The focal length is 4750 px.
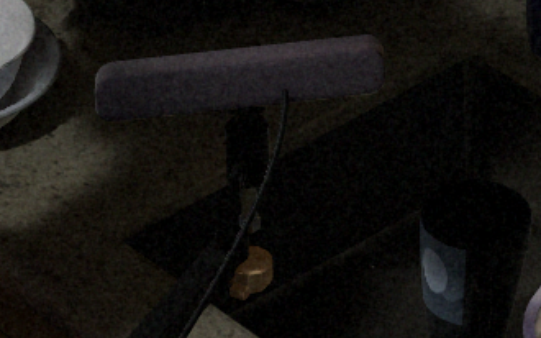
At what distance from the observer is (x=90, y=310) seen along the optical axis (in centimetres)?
368.7

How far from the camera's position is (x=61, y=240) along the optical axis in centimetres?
376.0

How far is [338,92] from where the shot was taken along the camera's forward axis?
2957 mm

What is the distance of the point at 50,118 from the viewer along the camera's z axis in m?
3.891

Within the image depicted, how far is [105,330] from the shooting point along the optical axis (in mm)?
3668

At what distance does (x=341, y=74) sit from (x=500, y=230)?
34.86 inches

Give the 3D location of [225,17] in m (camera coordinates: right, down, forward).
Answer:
(-0.038, -0.128, 4.002)

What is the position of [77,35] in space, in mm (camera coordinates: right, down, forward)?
(-162, -112, 3985)

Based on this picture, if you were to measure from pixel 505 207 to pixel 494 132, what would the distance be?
205 mm

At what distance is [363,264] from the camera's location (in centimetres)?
397.6

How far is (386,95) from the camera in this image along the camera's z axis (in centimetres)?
392.9

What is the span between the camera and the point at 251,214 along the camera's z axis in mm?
2929
